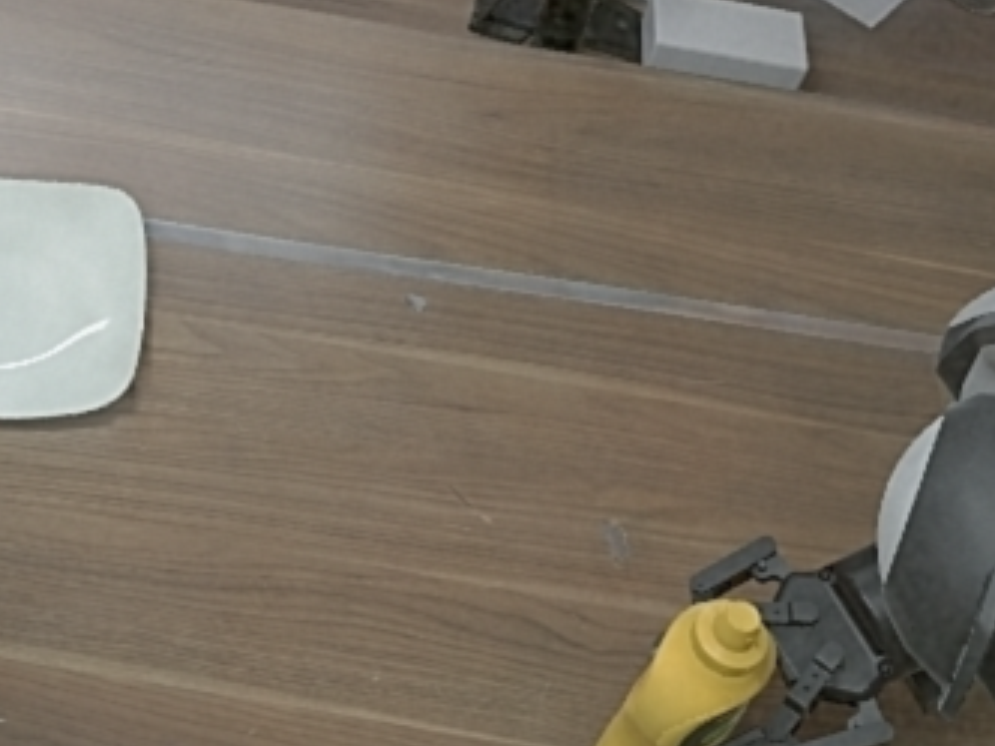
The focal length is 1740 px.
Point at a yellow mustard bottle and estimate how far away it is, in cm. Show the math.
Pixel: (657, 708)
Endpoints: (632, 687), (721, 742)
Size in the image = √((721 - 632)² + (742 - 687)²) = 105 px
Real size ≈ 6.2 cm
Distance = focal length × real size / size in the image = 1740 × 6.2 / 105 = 102.7 cm
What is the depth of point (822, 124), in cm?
150.1
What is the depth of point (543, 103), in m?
1.479
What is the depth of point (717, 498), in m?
1.239
